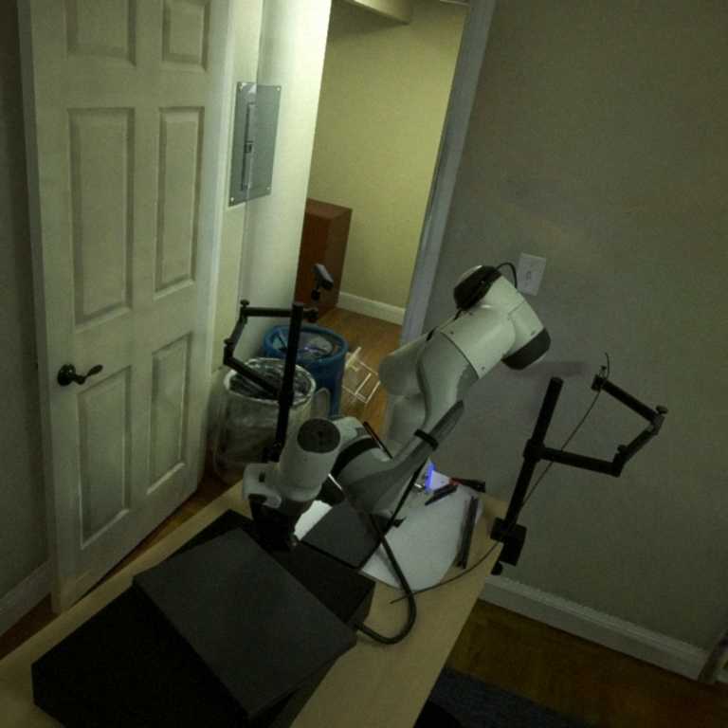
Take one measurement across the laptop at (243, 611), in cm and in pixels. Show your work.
Physical size ~ 23.0 cm
Edge pixels: (190, 655), (289, 573)
Size in the image = sqrt((289 - 190)**2 + (655 - 573)**2) = 129 px
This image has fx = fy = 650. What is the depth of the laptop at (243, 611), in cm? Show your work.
Distance from the camera = focal length * physical size / size in the image = 650 * 23.0 / 129 = 115.9 cm
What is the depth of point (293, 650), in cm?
104.2
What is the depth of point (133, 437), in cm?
223.9
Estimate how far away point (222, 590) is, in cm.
113.2
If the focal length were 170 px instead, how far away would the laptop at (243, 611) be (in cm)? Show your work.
Distance from the camera = focal length * physical size / size in the image = 170 * 23.0 / 129 = 30.3 cm
